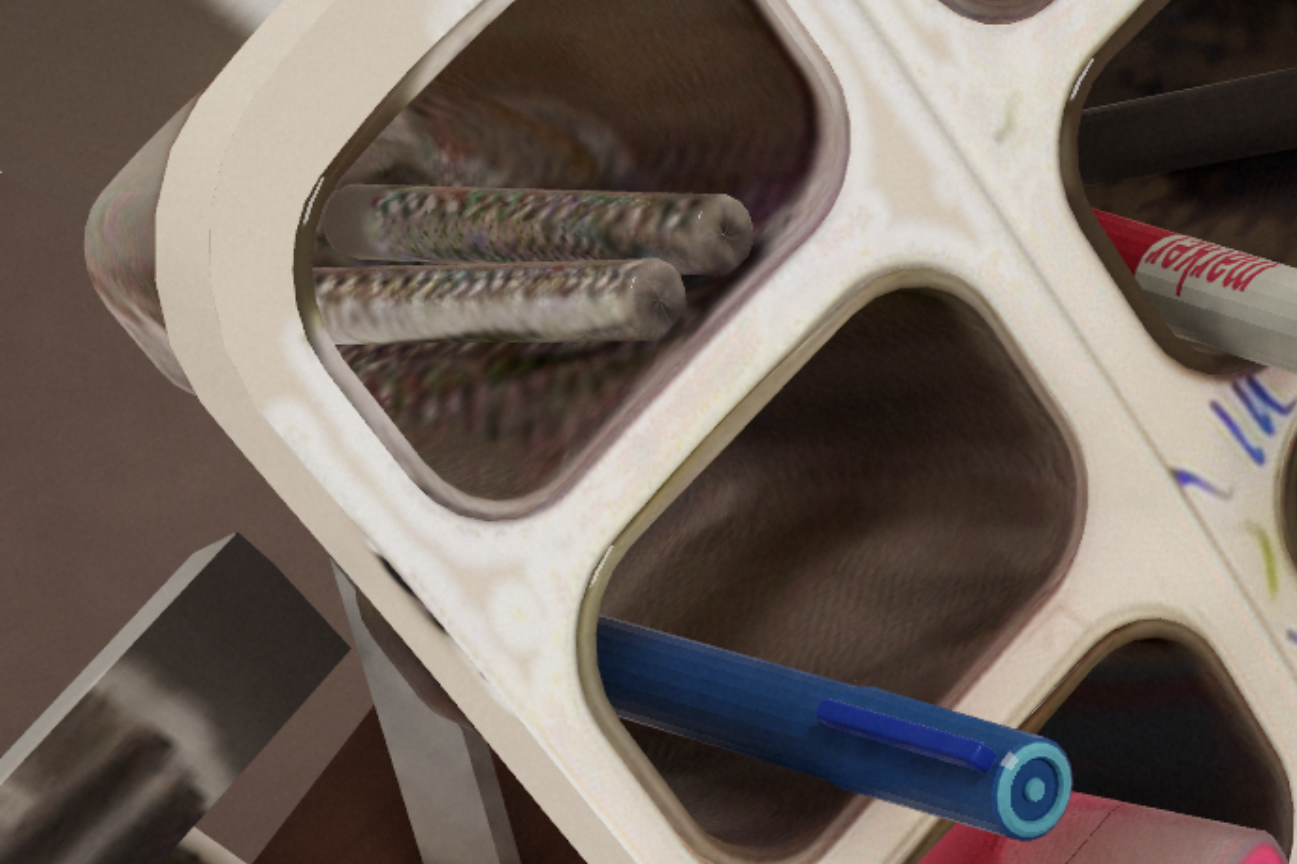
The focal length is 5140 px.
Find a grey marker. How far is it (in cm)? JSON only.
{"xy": [1205, 307], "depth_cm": 73.4}
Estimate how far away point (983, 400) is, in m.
0.73
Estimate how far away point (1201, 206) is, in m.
0.78
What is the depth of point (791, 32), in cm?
68.8
